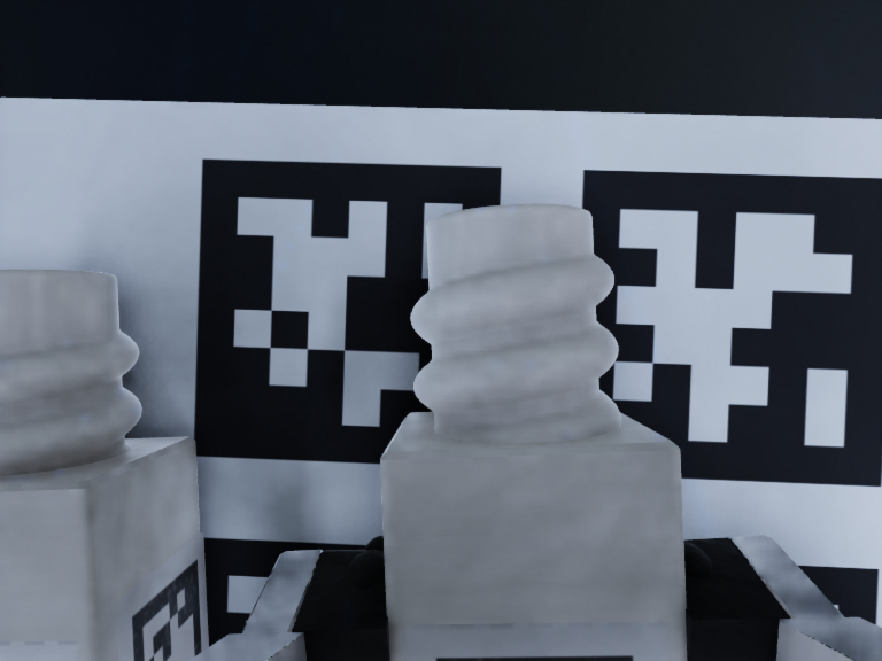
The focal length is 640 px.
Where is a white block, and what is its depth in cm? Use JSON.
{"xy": [538, 544], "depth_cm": 6.3}
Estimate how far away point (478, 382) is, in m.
0.067
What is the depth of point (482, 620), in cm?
6.3
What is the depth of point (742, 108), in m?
0.099
